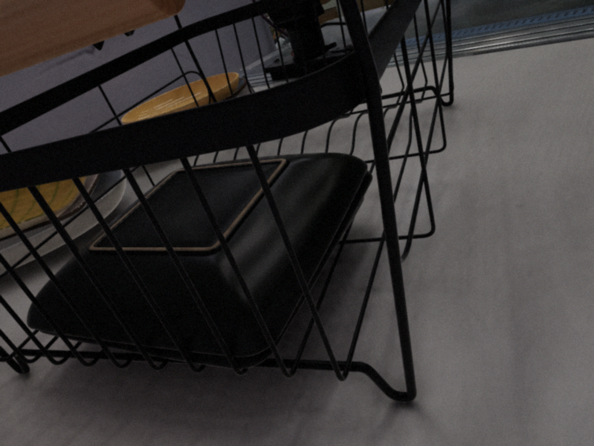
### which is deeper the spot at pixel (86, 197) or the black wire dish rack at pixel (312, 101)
the spot at pixel (86, 197)

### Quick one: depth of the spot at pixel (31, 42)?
12.0 cm

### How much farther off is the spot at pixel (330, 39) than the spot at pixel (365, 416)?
87.7 cm

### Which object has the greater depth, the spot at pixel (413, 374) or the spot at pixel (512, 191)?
the spot at pixel (512, 191)

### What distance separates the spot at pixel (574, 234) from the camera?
27.8 cm

